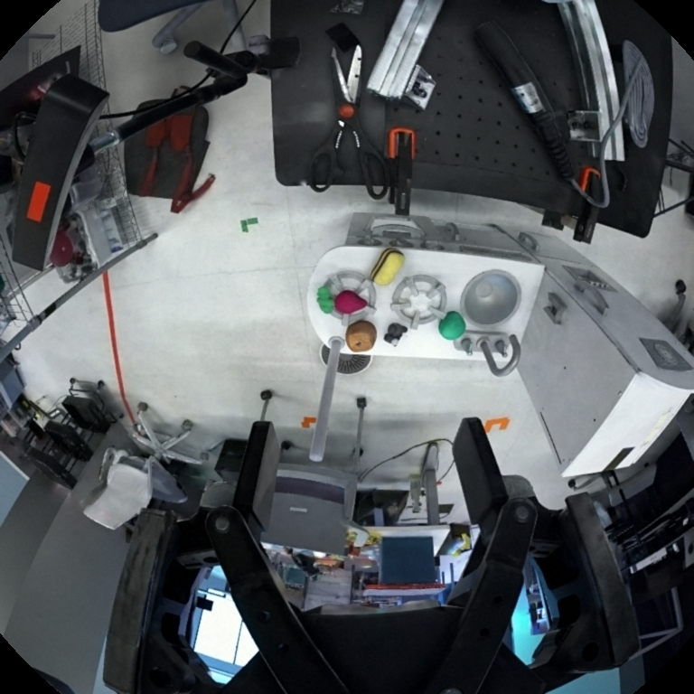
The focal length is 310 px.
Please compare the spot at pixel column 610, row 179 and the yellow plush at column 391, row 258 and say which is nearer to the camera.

Between the spot at pixel column 610, row 179 and the yellow plush at column 391, row 258, the lens is nearest to the spot at pixel column 610, row 179.

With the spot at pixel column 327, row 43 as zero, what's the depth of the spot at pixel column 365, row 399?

Depth-wise, the spot at pixel column 365, row 399 exceeds the spot at pixel column 327, row 43 by 1320 mm.

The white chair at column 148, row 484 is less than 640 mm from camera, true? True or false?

False.

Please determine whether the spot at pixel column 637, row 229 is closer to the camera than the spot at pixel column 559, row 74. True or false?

False.

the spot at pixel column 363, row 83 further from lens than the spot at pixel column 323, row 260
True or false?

False.

